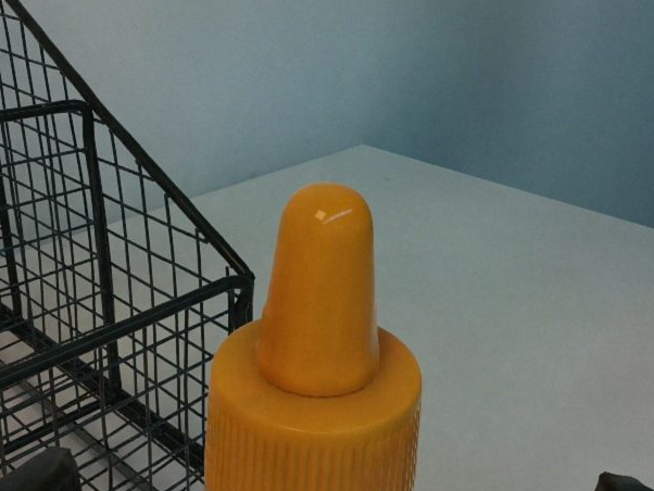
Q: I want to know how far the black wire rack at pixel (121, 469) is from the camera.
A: About 11.2 in.
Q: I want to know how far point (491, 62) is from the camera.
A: About 35.0 in.
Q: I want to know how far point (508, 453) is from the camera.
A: About 12.4 in.
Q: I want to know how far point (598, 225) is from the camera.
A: About 22.3 in.
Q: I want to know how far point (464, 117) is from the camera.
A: About 34.6 in.
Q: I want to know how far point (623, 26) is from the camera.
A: About 48.1 in.
